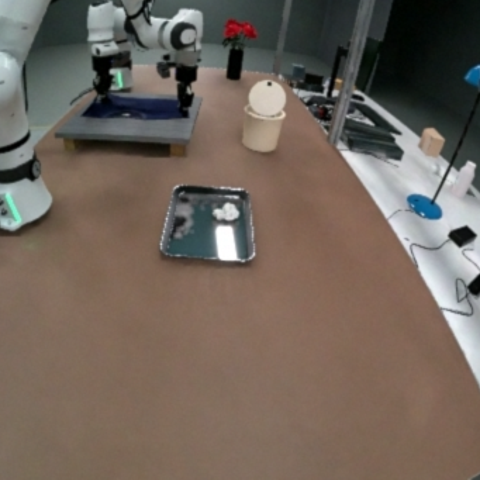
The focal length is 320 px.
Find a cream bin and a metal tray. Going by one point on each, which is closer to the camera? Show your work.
Cream bin: pixel (259, 138), depth ≈ 105.1 cm
Metal tray: pixel (190, 234), depth ≈ 70.9 cm
Depths: 70.9 < 105.1
Answer: metal tray
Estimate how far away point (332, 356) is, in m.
0.509
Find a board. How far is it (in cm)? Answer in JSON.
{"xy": [141, 133], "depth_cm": 92.4}
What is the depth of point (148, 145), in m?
1.023
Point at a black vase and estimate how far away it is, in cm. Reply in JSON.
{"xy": [234, 55], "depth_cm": 174.0}
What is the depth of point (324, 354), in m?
0.512
